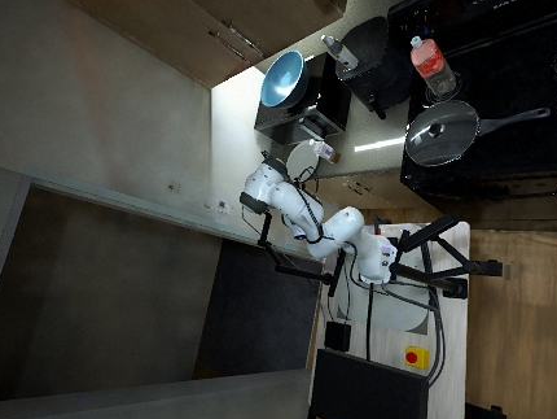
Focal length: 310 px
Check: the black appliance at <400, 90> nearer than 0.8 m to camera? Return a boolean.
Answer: False
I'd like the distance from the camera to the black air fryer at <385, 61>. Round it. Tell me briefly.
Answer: 1.3 m from the camera.
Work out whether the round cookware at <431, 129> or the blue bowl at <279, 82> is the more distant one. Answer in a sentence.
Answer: The blue bowl sits farther back.
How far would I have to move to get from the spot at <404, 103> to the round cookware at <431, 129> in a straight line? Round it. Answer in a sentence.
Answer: That's roughly 0.4 m.
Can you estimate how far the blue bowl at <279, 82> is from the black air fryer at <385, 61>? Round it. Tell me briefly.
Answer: About 0.6 m.
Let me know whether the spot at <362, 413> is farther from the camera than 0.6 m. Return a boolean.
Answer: True
